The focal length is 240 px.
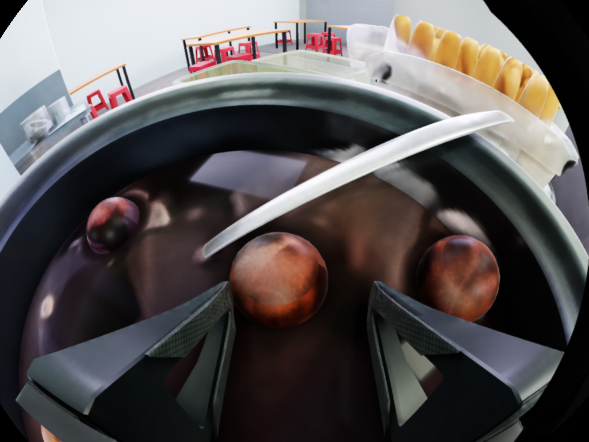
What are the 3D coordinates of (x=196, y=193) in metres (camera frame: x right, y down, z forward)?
(-0.066, -0.019, 0.152)

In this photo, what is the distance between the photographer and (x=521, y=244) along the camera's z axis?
0.080 m

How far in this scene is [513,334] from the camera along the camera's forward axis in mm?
79

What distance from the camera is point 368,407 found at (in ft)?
0.240

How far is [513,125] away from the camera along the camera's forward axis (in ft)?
0.745

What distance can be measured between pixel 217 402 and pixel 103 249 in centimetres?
11.9

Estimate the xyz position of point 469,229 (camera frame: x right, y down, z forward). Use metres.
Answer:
(0.103, 0.005, 0.115)

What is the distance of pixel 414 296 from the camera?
0.341 feet

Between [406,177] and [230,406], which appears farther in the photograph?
[406,177]

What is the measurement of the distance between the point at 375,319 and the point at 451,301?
0.036 metres

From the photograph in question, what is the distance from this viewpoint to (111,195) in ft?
0.506

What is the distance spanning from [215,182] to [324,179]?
0.087 meters

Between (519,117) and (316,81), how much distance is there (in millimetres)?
325

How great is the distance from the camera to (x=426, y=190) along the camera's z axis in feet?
0.440

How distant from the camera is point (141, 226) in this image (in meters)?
0.134

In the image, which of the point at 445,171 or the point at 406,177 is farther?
the point at 406,177

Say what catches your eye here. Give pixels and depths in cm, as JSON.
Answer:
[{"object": "utensil", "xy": [389, 155], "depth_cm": 9.8}, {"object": "reddish-brown ball", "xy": [270, 290], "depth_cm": 8.9}, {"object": "fried dough stick", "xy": [527, 97], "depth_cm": 19.0}]
